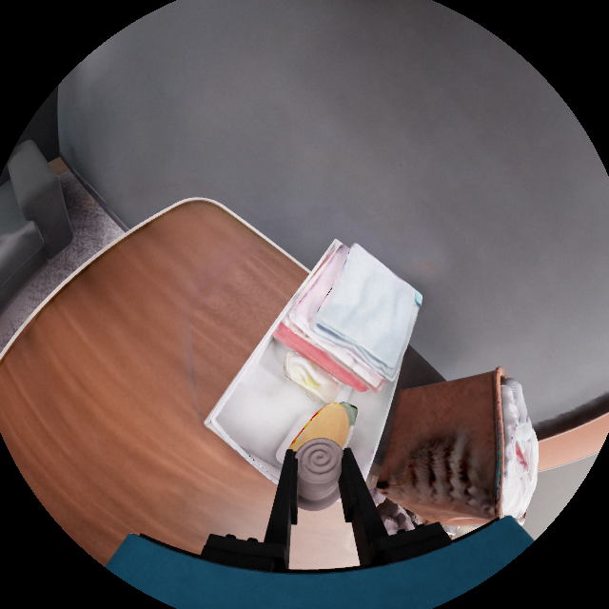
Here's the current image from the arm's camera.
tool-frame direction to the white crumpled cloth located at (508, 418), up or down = Down.
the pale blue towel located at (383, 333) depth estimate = 0.315 meters.
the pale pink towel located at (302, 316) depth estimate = 0.287 meters.
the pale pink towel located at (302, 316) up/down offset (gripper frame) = Up 0.077 meters.
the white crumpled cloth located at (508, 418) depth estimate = 0.173 meters.
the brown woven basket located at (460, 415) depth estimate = 0.223 meters.
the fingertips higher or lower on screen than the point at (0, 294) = Lower.
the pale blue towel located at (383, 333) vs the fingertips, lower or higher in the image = Higher.
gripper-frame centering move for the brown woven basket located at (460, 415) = Right 0.194 meters, down 0.050 meters.
